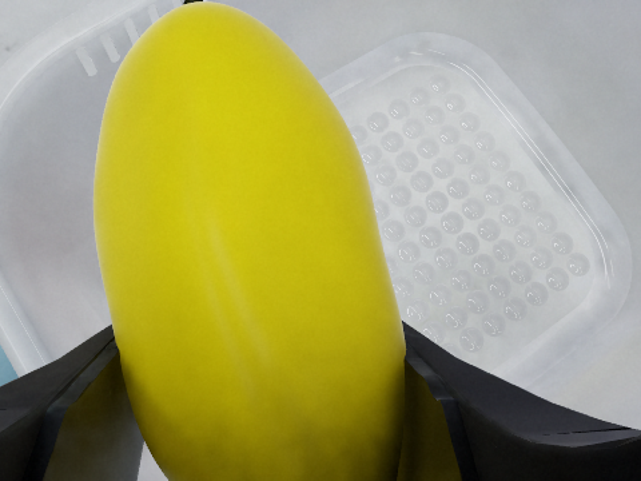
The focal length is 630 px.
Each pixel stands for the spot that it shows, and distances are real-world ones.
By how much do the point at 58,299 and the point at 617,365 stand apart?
0.905 ft

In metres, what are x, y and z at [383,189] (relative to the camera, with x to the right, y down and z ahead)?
(0.041, -0.033, 0.410)

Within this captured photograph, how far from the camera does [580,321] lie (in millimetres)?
398

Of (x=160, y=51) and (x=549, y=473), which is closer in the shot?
(x=549, y=473)

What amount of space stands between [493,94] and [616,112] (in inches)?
3.49

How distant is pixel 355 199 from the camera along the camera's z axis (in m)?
0.116

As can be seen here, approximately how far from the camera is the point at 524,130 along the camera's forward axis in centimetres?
42.6

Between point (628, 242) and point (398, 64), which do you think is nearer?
point (628, 242)

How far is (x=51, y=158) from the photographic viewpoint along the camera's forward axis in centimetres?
29.1

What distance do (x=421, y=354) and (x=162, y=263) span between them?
0.048 meters

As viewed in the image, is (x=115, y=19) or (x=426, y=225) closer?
(x=115, y=19)

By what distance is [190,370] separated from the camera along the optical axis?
0.321 ft

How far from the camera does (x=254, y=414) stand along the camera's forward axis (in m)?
0.095

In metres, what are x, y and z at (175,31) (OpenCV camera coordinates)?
(-0.028, -0.041, 0.121)

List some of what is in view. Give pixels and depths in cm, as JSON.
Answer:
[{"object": "yellow fake fruit", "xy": [217, 123], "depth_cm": 10.9}]

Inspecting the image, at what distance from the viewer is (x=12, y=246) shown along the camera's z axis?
26.1cm

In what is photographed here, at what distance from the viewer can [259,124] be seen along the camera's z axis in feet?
0.363
